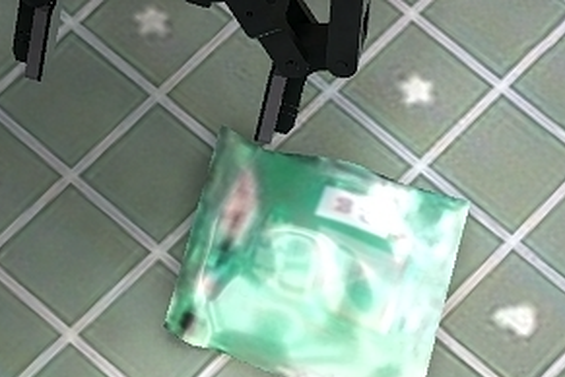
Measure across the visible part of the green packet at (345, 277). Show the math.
Physical size ≈ 10.4 cm
Opposite edges: (190, 233), (444, 306)
Apparent size = √((444 - 190)² + (306 - 233)²) = 264 px
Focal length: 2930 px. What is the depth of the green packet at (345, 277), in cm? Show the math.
Distance from the camera = focal length · physical size / apparent size = 2930 · 10.4 / 264 = 115.4 cm
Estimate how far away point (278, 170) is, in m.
1.170
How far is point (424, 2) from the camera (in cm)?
120.4
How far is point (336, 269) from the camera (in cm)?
114.9
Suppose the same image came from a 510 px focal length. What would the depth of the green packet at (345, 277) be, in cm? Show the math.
Distance from the camera = focal length · physical size / apparent size = 510 · 10.4 / 264 = 20.1 cm
